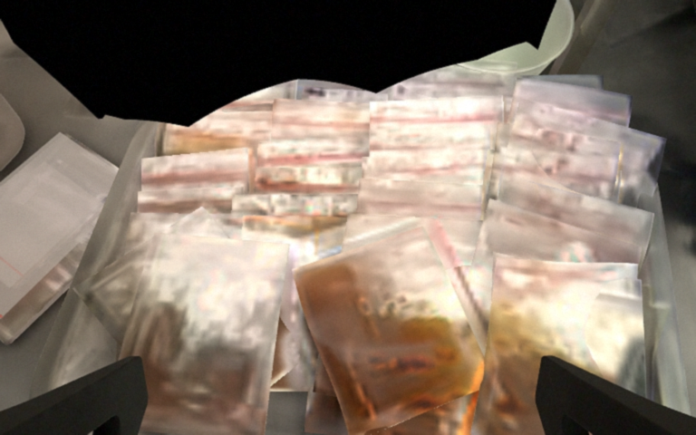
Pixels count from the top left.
Is the filled sauce sachet located at (x=391, y=363) left or right of the robot hand?
Answer:
Right
Does reaching pixel (x=563, y=26) mean moving the hand left or right?
Answer:
Right
Is the gripper lined up with pixel (x=265, y=217) to within 2 centimeters?
Answer:
No
fingertips to pixel (x=176, y=324) under 37 centimeters?
Answer:
Yes
